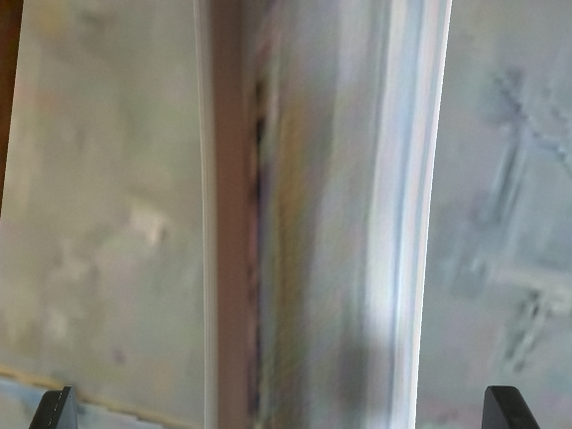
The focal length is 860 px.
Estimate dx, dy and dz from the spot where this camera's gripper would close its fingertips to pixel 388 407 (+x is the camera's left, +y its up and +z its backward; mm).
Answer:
(-24, -1, 8)

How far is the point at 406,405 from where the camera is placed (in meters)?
0.192

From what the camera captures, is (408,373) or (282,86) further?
(408,373)

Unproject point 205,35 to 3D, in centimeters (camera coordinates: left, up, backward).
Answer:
(1.6, 3.5, -16.6)

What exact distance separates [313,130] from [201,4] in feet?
0.110

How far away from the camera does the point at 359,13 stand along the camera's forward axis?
152 millimetres

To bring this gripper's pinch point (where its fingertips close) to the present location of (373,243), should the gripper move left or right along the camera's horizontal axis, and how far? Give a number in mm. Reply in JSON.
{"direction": "right", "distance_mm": 19}

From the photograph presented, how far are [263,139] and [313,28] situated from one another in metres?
0.023

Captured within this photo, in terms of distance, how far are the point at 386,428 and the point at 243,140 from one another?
0.235ft

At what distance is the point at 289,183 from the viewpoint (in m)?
0.163

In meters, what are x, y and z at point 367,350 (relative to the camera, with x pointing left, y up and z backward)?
(-0.017, -0.028, -0.177)

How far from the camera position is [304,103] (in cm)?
15.7

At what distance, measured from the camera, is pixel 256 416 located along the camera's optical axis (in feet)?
0.601

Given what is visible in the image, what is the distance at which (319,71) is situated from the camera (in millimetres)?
155

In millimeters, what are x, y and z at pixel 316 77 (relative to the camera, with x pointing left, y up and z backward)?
(-5, 25, -155)

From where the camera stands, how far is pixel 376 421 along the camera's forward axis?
0.185 metres

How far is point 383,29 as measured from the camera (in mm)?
154

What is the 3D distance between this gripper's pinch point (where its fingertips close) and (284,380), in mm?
17

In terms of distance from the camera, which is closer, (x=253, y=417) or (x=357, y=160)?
(x=357, y=160)

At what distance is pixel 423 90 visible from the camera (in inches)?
6.50

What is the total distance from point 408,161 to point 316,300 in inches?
1.30

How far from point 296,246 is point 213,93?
1.35 inches

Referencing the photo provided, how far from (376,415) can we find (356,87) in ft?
0.236
